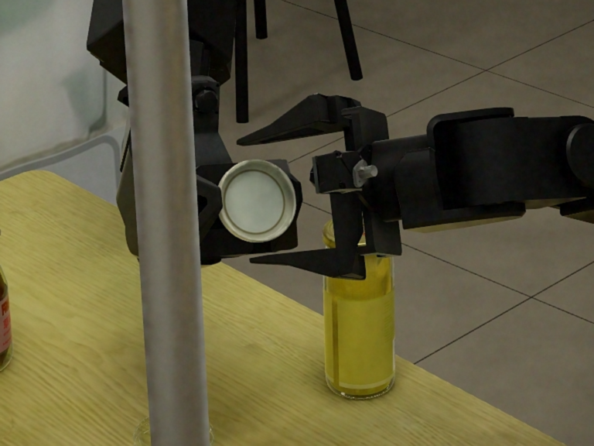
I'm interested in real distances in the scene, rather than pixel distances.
The estimated distance from pixel (274, 166) to pixel (451, 337) is 1.8 metres.
Ranking pixel (503, 391) and pixel (354, 306) by depth, the farther comes out as pixel (503, 391).
From the lens, pixel (274, 166) is about 1.7 metres away.
